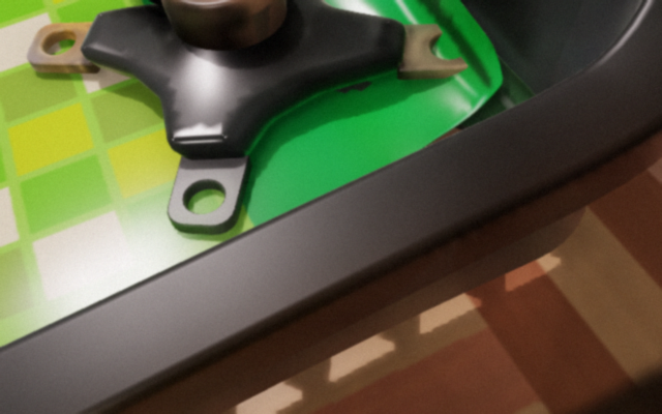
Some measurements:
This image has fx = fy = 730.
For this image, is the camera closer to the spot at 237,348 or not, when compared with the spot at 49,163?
Yes.
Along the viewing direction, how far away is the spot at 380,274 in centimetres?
Approx. 10.2 centimetres.
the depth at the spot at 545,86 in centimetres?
Approx. 16.8 centimetres.
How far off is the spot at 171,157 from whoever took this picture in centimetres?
Approx. 18.1 centimetres.
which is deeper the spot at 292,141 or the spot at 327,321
The spot at 292,141.
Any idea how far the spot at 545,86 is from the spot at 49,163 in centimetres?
Approx. 12.2 centimetres.
